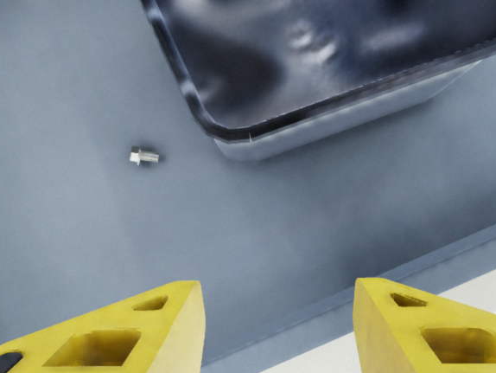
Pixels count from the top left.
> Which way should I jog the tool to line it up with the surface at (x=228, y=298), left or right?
left
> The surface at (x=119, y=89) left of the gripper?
Yep.
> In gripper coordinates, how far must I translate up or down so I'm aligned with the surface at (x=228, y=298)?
12.3 cm down.
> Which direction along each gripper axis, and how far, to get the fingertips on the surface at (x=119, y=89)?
9.9 cm left, 2.3 cm down, 19.9 cm forward.
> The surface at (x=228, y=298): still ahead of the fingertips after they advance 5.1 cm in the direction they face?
Yep.
